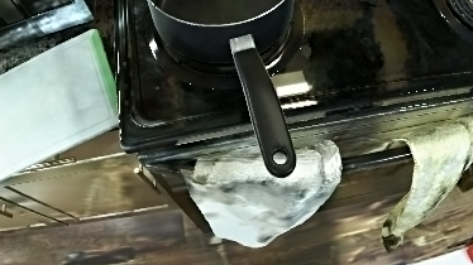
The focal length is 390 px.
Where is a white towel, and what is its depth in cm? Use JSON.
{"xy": [245, 202], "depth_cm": 60.4}
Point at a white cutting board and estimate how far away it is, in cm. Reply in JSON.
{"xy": [63, 105], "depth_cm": 59.5}
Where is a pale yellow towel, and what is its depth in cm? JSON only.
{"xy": [459, 150], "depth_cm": 51.3}
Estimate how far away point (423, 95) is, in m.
0.49
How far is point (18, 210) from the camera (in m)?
1.03
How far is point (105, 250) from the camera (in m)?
1.38
